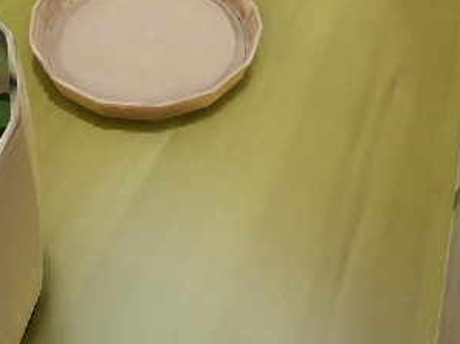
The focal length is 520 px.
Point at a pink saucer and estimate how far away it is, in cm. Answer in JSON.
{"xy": [172, 59], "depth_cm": 31.7}
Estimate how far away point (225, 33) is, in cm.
33.6
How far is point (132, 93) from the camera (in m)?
0.30
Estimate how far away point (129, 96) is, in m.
0.30
